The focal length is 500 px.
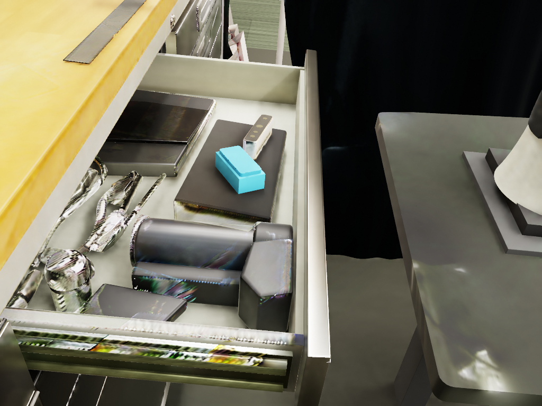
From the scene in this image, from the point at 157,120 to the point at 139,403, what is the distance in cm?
45.3

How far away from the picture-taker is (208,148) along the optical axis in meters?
0.63

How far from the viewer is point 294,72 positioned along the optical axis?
775 mm

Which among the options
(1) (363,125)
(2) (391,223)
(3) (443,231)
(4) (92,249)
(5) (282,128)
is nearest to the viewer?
(4) (92,249)

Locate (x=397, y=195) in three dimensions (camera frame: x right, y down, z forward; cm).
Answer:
(17.3, -1.0, 68.8)

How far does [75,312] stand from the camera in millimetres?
450

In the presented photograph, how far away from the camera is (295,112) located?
78.7 centimetres

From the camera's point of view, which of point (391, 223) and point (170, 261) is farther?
point (391, 223)

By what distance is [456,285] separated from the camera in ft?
1.85

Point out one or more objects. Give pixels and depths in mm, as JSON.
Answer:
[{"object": "dark grey ruler", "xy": [98, 38], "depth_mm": 545}, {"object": "light blue block", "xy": [241, 165], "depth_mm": 549}, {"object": "chrome cylinder", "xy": [64, 266], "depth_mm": 427}]

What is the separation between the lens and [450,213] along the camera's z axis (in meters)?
0.67

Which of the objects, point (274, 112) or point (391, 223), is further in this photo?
point (391, 223)

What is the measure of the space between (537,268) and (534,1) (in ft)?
2.70

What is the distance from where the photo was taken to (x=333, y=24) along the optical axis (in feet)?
3.99

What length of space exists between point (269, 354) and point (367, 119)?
1072 mm

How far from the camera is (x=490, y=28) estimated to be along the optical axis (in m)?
1.18

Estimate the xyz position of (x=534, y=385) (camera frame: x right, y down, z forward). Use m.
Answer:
(0.245, 0.170, 0.469)

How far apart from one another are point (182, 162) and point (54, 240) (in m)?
0.18
